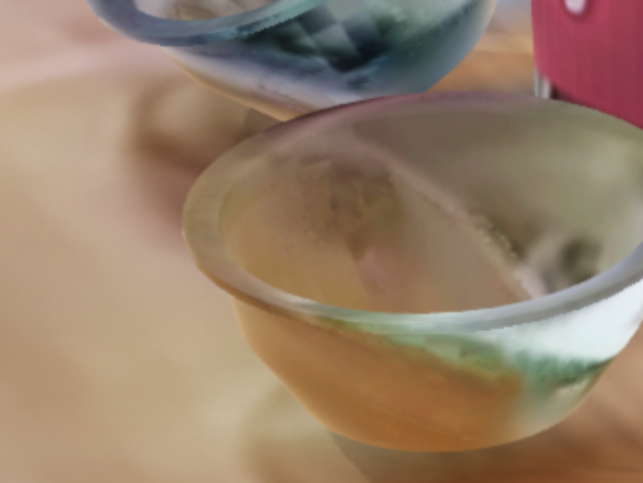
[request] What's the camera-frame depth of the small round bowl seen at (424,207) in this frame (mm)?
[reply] 914 millimetres
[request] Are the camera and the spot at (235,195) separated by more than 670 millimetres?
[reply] yep
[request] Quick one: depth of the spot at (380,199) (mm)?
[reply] 913 millimetres
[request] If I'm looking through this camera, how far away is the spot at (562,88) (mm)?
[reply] 949 millimetres
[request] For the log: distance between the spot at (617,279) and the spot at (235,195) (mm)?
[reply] 72 millimetres
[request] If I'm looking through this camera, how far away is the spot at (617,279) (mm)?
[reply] 854 millimetres
